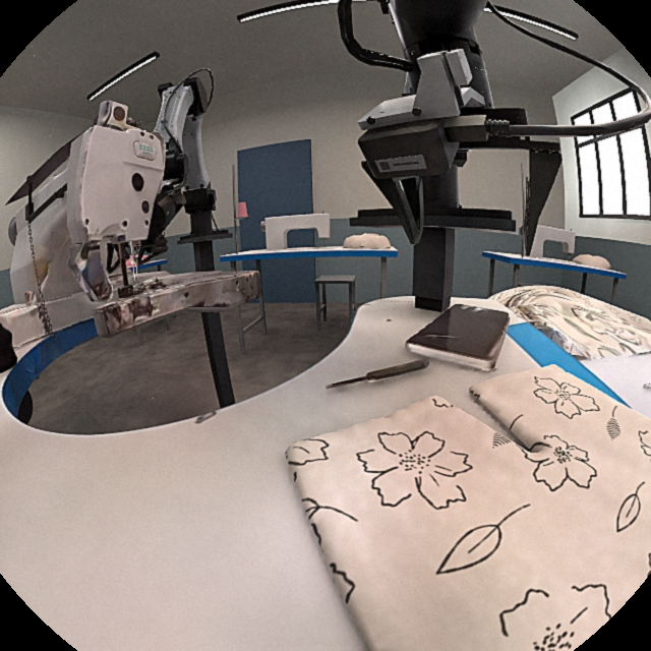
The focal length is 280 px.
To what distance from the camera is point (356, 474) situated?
0.314ft

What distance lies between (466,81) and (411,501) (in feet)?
0.518

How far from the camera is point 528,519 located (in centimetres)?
6.3

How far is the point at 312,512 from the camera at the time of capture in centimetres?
8.3

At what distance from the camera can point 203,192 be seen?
631mm

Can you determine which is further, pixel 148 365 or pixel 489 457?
pixel 148 365

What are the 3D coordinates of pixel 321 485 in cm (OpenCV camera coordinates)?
(-0.1, 5.8, 9.2)

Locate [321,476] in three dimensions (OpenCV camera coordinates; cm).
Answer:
(-0.1, 5.7, 9.6)

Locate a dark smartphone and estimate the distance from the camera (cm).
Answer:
[471,339], 21.8 cm

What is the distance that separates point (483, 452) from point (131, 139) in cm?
41.4

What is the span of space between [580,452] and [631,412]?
67mm

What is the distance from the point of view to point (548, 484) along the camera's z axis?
0.073m

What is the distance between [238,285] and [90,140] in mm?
359

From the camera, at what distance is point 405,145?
0.340ft

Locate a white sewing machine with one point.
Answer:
(44,280)

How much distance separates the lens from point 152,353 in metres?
2.130

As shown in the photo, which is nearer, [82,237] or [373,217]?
[82,237]

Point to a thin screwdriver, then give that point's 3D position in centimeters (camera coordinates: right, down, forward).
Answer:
(396,372), at (4.7, 3.1, 18.2)

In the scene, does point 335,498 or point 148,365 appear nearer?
point 335,498

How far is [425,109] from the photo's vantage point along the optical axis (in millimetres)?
91
